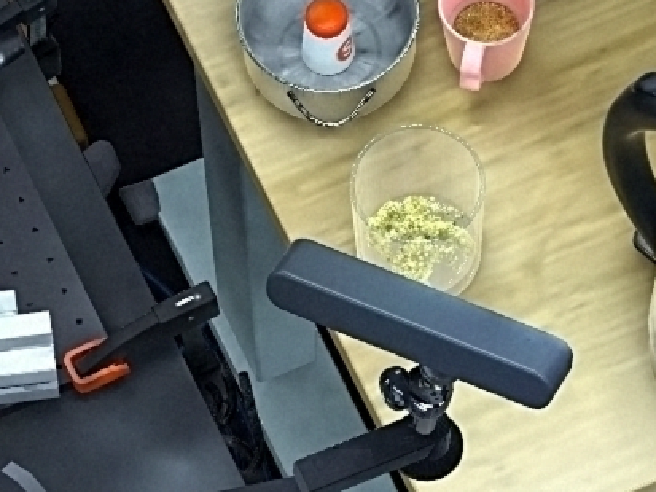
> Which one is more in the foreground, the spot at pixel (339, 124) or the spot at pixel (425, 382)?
The spot at pixel (425, 382).
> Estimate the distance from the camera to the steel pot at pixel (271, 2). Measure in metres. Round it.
3.2 m.
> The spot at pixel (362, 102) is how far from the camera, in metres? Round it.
3.1 m.
